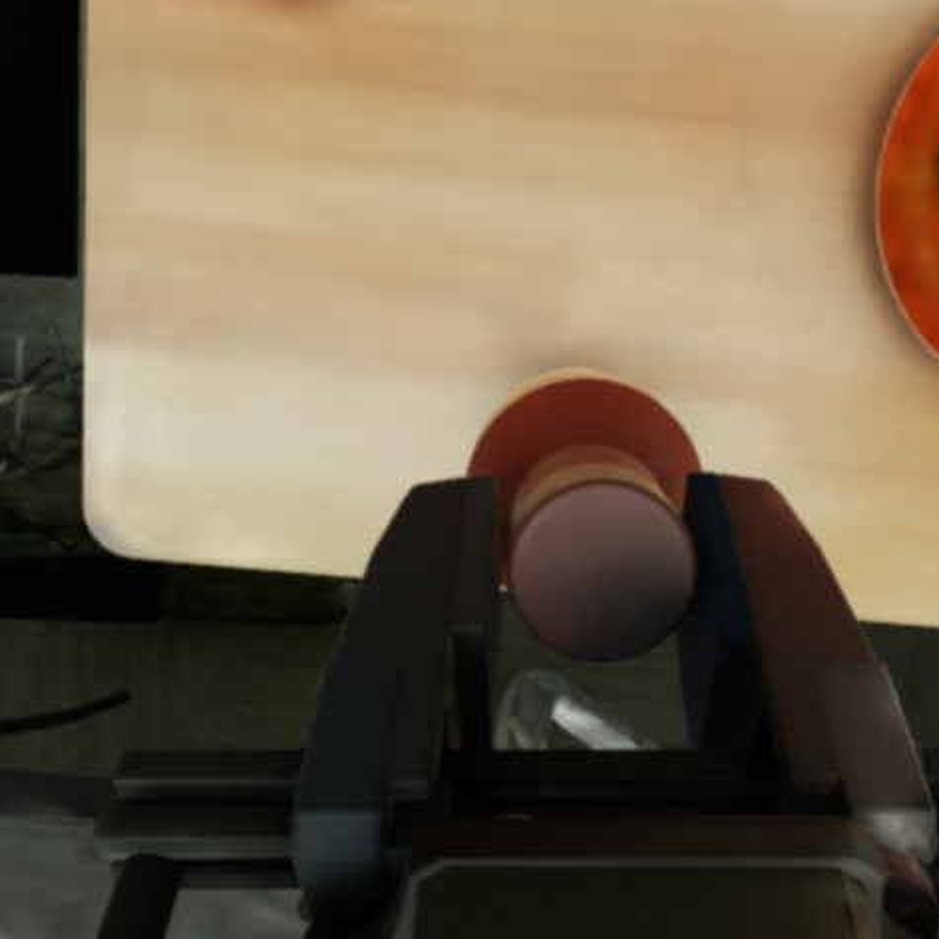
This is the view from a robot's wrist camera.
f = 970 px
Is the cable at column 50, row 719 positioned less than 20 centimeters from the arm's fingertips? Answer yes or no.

no

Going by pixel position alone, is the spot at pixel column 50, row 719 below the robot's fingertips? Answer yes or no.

yes

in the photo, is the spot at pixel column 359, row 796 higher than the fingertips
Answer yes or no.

no

